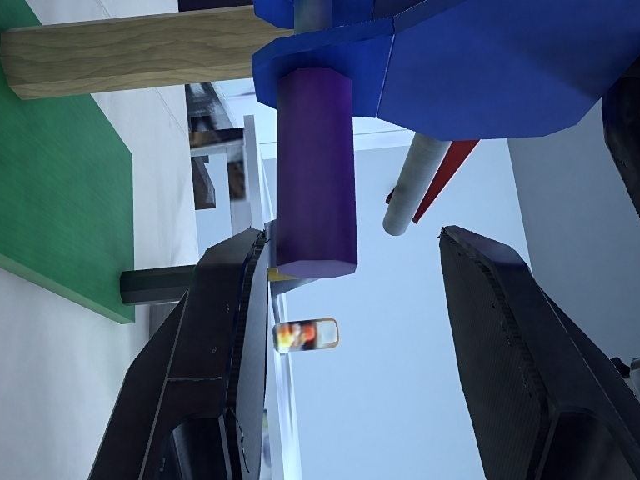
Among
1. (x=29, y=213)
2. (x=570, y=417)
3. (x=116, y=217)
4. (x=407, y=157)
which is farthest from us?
(x=116, y=217)

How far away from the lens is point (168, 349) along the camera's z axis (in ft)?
0.247

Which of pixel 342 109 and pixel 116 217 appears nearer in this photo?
pixel 342 109

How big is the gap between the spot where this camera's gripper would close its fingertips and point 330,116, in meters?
0.024

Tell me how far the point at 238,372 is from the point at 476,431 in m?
0.044

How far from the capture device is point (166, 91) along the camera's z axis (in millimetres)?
552

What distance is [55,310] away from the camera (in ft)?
0.836

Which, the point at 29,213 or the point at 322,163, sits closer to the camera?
the point at 322,163

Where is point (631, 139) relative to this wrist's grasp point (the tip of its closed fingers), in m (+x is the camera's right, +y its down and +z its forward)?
(0.058, -0.021, 0.016)

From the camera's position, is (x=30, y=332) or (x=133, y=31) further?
(x=30, y=332)

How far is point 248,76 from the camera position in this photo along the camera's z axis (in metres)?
0.220

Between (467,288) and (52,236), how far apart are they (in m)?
0.192

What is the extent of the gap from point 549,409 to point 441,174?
0.630ft

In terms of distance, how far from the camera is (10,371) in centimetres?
21.0

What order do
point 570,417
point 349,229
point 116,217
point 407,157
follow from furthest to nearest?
point 116,217 > point 407,157 > point 349,229 > point 570,417

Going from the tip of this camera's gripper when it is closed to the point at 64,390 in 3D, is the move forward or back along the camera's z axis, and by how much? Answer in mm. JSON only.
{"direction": "forward", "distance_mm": 145}

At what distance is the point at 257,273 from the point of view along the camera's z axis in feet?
0.281

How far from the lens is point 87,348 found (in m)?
0.288

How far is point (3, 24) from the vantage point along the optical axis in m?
0.208

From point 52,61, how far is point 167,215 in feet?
0.995

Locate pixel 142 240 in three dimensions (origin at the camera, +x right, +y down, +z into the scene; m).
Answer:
(-0.125, 0.000, 0.415)

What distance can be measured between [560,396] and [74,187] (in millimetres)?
245

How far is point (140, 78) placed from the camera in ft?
0.699

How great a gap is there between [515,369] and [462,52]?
0.068 m

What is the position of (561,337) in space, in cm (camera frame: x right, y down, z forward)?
(2.8, 1.1, 6.9)

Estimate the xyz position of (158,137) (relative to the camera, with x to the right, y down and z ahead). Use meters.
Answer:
(-0.136, -0.086, 0.500)

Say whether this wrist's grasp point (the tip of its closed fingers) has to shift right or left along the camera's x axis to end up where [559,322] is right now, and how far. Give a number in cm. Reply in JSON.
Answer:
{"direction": "right", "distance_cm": 2.2}
